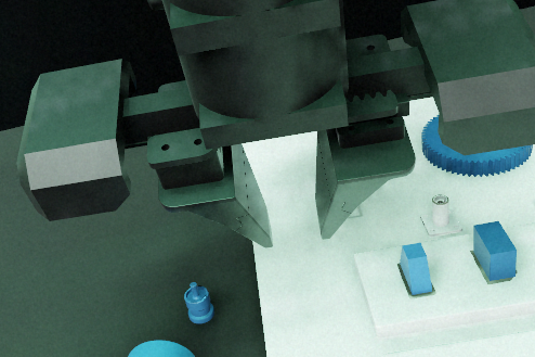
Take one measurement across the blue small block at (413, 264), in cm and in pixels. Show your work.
Actual size ≈ 2.3 cm
Edges: (410, 244), (418, 293)
Apparent size = √((418 − 410)² + (293 − 244)²) = 50 px
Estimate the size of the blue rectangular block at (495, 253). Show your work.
Actual size ≈ 2.6 cm
Edges: (490, 222), (499, 278)
Apparent size = √((499 − 490)² + (278 − 222)²) = 57 px
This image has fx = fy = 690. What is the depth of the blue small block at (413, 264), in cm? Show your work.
Depth = focal length × actual size / apparent size = 690 × 2.3 / 50 = 31.7 cm
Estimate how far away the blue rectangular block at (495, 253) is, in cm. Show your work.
Depth = focal length × actual size / apparent size = 690 × 2.6 / 57 = 31.5 cm
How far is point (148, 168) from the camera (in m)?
0.484
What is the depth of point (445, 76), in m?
0.225
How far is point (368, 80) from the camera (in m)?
0.244
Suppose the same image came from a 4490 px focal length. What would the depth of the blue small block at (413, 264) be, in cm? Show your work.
Depth = focal length × actual size / apparent size = 4490 × 2.3 / 50 = 206.5 cm
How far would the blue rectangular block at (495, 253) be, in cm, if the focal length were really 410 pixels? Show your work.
Depth = focal length × actual size / apparent size = 410 × 2.6 / 57 = 18.7 cm
